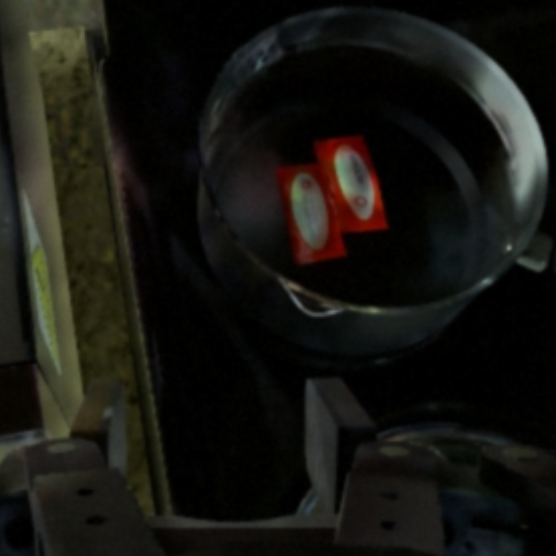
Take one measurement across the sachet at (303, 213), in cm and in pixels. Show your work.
True size ≈ 3.4 cm
Edges: (286, 217), (334, 207)
Apparent size = √((334 − 286)² + (217 − 207)²) = 49 px
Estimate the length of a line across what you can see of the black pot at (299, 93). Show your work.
True size ≈ 20.5 cm
Edges: (199, 192), (547, 166)
Apparent size = √((547 − 199)² + (192 − 166)²) = 349 px
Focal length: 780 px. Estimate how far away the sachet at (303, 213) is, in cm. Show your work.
Distance from the camera = focal length × true size / apparent size = 780 × 3.4 / 49 = 54.1 cm
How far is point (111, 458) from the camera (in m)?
0.144
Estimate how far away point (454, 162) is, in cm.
54.6
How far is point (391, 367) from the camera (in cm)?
51.1
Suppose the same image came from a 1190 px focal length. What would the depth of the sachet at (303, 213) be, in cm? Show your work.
Distance from the camera = focal length × true size / apparent size = 1190 × 3.4 / 49 = 82.6 cm
